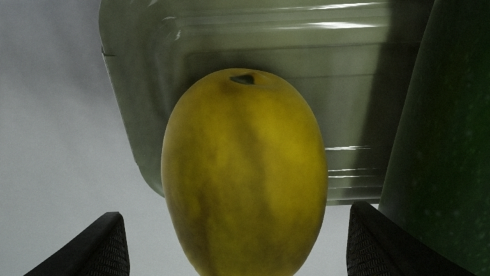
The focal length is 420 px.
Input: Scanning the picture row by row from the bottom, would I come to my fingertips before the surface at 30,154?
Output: Yes.
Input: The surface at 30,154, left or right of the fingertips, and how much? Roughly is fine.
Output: 4in left.
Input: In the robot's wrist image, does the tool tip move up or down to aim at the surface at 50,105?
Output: Up.
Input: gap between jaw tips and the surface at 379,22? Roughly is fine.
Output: About 3in.
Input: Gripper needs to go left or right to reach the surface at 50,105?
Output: Left.
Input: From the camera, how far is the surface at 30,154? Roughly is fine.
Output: About 9in.
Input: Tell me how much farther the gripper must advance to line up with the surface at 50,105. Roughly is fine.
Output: About 4in.
